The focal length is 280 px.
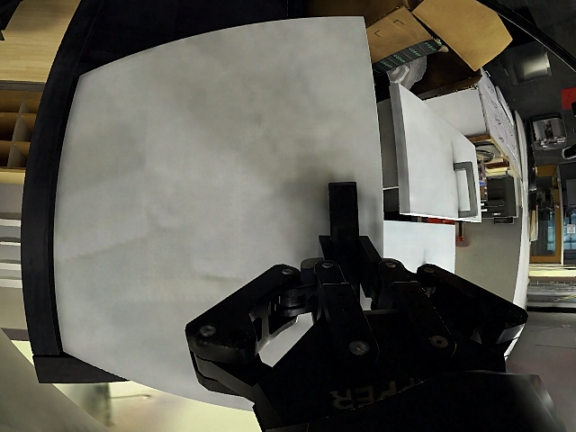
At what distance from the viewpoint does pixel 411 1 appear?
303mm

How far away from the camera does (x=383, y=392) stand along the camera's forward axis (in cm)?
6.0

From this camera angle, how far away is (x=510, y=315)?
0.079 m

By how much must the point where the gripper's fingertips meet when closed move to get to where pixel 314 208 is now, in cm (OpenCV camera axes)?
(-1.6, -2.7, 1.7)

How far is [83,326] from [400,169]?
38.7cm

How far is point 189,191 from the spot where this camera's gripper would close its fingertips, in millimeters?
121

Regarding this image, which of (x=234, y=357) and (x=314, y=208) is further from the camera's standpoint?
(x=314, y=208)

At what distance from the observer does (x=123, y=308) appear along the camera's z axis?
0.207m

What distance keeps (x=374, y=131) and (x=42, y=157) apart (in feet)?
1.103

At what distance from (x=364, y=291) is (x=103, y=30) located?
444mm

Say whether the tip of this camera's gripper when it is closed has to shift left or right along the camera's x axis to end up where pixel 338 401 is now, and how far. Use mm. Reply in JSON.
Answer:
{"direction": "left", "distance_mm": 21}

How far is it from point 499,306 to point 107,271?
0.280m

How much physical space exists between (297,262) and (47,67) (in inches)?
46.09

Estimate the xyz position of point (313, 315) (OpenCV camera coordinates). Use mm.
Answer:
(12, 46, 123)

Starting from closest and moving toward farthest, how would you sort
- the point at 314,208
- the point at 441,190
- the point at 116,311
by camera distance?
1. the point at 314,208
2. the point at 116,311
3. the point at 441,190

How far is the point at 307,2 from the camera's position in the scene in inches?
20.00

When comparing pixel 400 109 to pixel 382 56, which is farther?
pixel 382 56

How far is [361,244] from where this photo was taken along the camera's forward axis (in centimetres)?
15.4

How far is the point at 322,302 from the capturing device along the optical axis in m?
0.097

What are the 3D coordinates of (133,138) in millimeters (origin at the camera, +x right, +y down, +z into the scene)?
(-139, -70, 217)

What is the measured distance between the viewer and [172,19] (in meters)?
0.329

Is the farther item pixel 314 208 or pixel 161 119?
pixel 161 119

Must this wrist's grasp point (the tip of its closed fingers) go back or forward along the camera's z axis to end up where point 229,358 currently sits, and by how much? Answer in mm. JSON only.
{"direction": "back", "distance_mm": 95}

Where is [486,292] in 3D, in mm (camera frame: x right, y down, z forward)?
(86, 33, 96)

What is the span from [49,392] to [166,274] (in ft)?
3.298

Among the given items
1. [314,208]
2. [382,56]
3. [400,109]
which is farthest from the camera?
[382,56]

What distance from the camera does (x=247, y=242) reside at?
19.3cm
